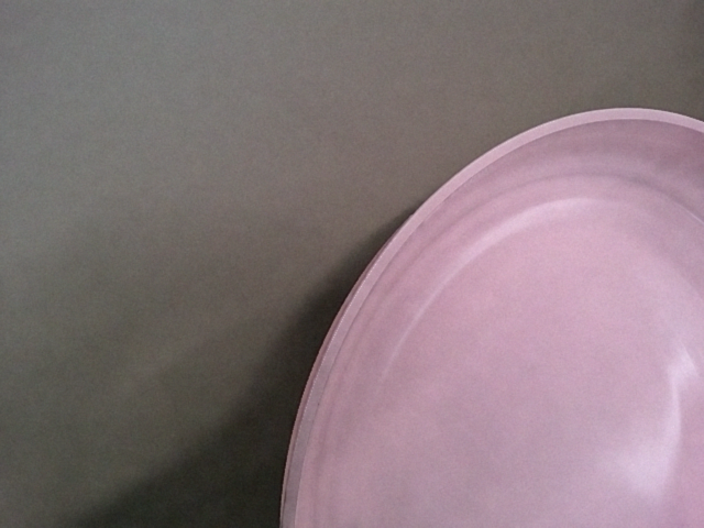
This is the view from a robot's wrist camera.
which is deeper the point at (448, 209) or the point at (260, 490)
the point at (260, 490)
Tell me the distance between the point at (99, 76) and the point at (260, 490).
approx. 12.9 centimeters
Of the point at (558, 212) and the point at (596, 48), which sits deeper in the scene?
the point at (596, 48)
